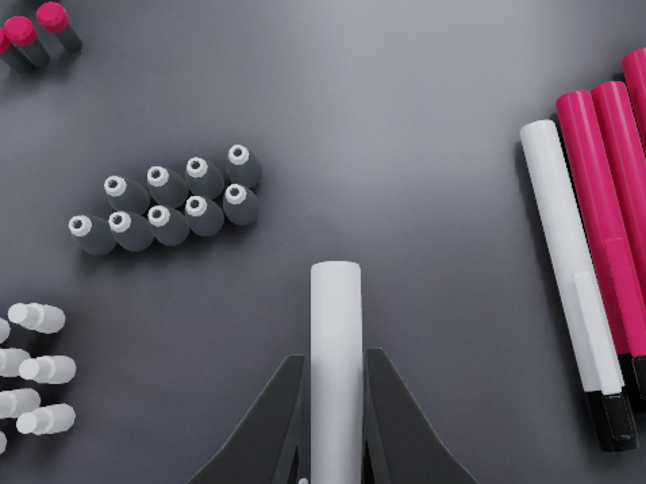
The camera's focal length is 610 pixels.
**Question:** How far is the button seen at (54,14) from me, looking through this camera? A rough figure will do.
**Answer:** 0.16 m

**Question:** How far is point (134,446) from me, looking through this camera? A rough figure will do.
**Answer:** 0.15 m

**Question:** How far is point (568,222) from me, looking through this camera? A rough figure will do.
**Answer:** 0.15 m

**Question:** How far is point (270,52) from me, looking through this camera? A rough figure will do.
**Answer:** 0.17 m

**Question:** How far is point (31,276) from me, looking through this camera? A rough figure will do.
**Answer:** 0.16 m

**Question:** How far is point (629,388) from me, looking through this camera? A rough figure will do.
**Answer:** 0.15 m

